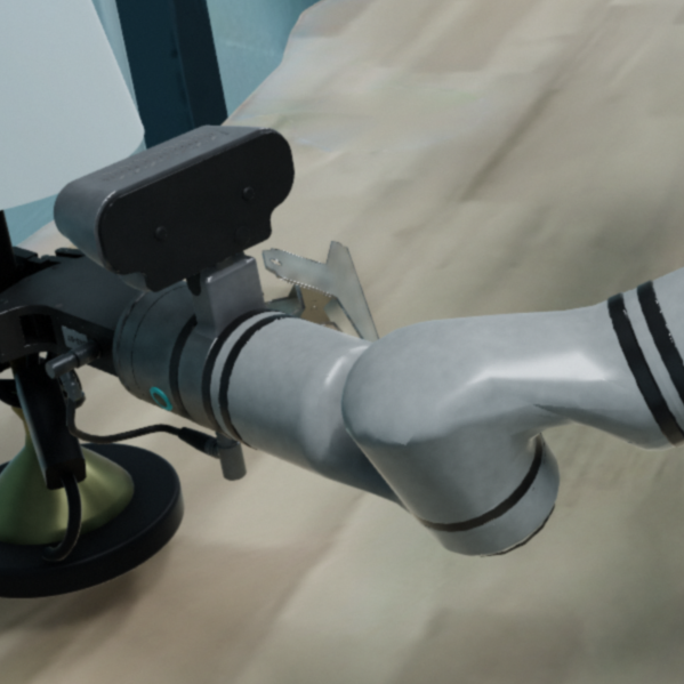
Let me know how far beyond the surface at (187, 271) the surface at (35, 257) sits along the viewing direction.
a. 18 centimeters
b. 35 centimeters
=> a.
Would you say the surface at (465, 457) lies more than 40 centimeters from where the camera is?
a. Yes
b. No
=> a.
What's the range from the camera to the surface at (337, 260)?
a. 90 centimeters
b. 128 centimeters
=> b.
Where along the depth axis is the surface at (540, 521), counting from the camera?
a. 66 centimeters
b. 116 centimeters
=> a.
